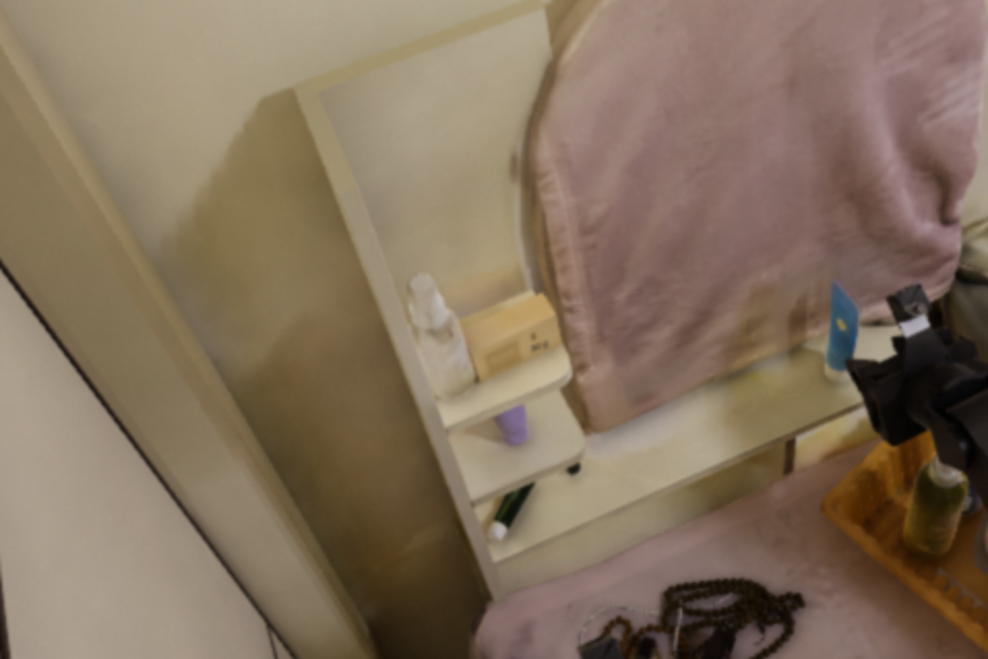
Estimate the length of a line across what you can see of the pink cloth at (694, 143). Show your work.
Actual span ~ 41.4 cm
Opposite edges: (531, 209), (987, 26)
Span in pixels = sqrt((987 - 531)**2 + (209 - 26)**2) = 491 px
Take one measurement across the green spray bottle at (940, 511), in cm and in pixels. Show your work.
Actual span ~ 4.6 cm
Opposite edges: (909, 501), (958, 517)
Span in pixels = sqrt((958 - 909)**2 + (517 - 501)**2) = 52 px
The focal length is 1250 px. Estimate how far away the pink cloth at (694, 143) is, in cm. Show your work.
Depth = focal length * actual span / span in pixels = 1250 * 41.4 / 491 = 105.4 cm
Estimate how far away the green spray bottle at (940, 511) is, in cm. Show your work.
Depth = focal length * actual span / span in pixels = 1250 * 4.6 / 52 = 110.6 cm
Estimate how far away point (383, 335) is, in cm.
111.4
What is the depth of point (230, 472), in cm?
101.0
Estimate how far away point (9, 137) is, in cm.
70.2
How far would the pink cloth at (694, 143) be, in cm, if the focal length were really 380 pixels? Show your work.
Depth = focal length * actual span / span in pixels = 380 * 41.4 / 491 = 32.0 cm
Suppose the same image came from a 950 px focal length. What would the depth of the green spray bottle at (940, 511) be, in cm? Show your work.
Depth = focal length * actual span / span in pixels = 950 * 4.6 / 52 = 84.0 cm
